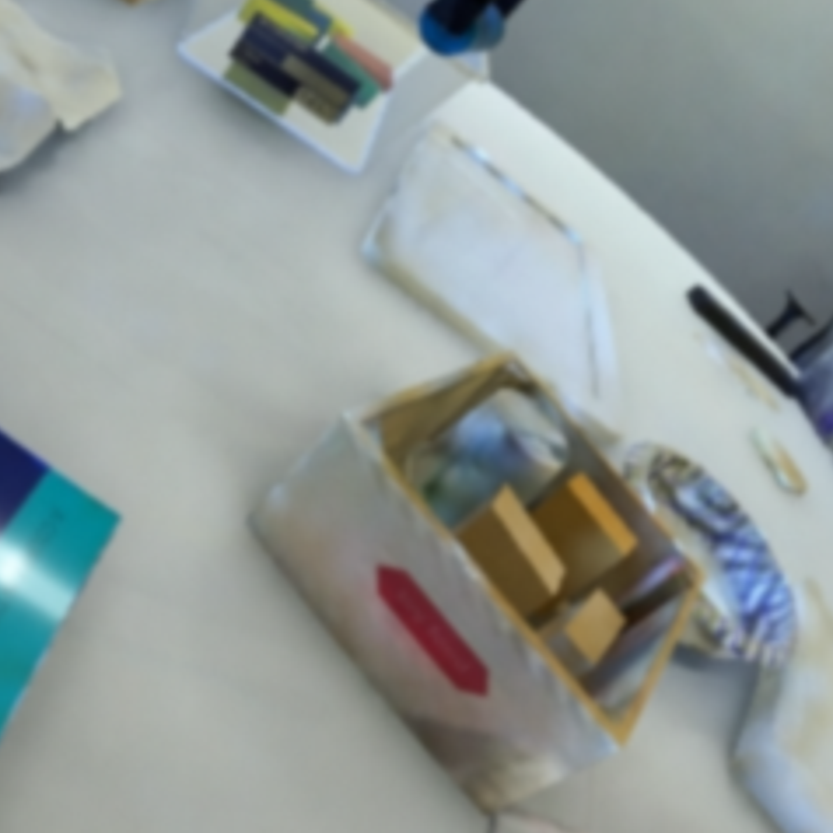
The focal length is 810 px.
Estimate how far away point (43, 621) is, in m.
0.15
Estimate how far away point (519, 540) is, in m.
0.26
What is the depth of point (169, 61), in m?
0.48
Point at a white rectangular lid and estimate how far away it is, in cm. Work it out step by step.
Location: (554, 292)
Edges: (395, 184), (615, 353)
Size in pixels = sqrt((615 - 395)^2 + (353 - 184)^2) = 277 px
Actual size: about 20.6 cm
Depth = focal length * actual size / size in pixels = 810 * 20.6 / 277 = 60.2 cm
